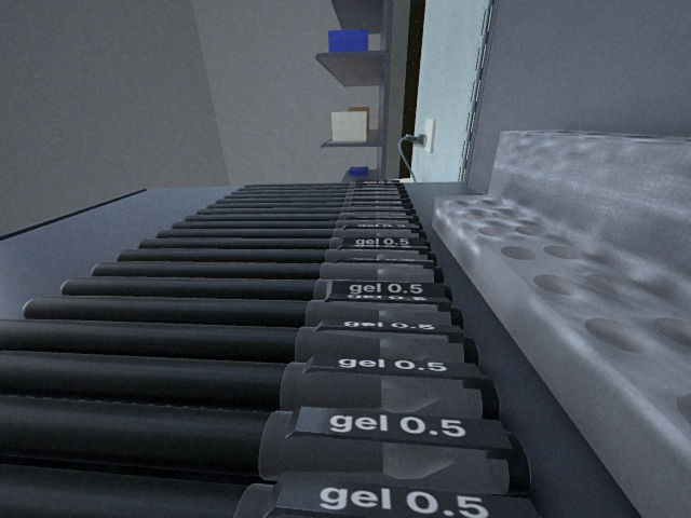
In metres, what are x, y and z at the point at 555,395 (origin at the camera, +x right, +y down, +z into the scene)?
(0.051, 0.033, 0.068)

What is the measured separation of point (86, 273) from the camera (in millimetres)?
134

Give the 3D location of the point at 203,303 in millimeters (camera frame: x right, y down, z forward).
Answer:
(-46, 14, 90)

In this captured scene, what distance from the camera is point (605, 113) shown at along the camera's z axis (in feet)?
0.405

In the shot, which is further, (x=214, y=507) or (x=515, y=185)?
(x=515, y=185)

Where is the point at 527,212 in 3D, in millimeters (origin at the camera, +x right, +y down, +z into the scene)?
(84, -22, 128)

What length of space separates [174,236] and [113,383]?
0.102 m

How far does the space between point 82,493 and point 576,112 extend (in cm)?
21.5

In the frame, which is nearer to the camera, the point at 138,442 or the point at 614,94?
the point at 138,442

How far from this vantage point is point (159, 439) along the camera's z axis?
5.2 centimetres

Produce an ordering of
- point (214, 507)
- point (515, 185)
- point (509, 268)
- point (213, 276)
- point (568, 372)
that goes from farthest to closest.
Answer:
1. point (515, 185)
2. point (213, 276)
3. point (509, 268)
4. point (568, 372)
5. point (214, 507)

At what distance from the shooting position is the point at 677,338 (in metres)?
0.065

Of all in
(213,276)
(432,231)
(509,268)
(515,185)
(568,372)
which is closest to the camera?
(568,372)

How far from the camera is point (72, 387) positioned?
0.217 feet

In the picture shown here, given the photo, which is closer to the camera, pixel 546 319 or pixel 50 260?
pixel 546 319

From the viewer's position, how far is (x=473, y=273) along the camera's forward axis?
115 mm

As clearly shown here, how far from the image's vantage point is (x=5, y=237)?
18.7cm

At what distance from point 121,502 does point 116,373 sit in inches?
1.27

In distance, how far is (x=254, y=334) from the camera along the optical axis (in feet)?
0.250

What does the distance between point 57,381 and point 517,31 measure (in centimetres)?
28.8

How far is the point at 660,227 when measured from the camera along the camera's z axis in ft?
0.238

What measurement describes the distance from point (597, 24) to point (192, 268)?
20.9 centimetres
